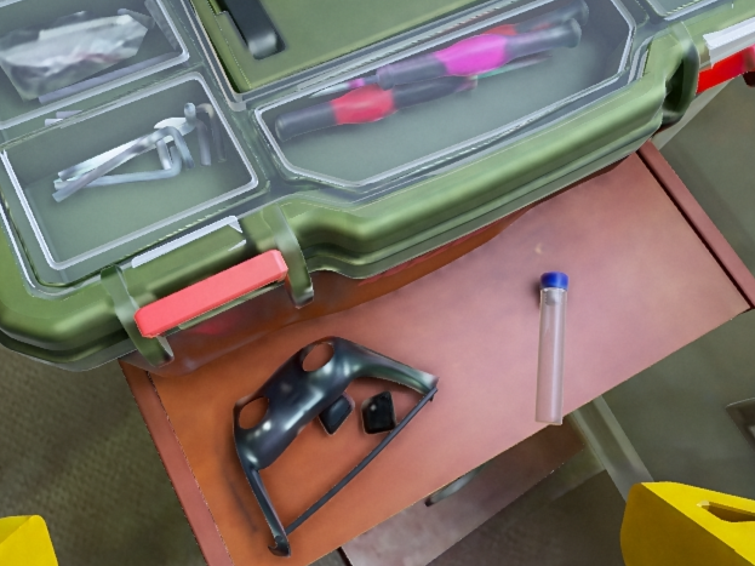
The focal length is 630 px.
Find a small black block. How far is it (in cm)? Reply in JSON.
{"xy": [382, 417], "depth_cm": 39.5}
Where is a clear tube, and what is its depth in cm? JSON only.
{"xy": [548, 404], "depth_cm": 39.8}
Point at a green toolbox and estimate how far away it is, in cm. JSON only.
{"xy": [159, 179], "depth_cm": 23.6}
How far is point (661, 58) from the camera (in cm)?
26.4
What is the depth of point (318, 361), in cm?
41.4
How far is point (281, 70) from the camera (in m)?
0.255
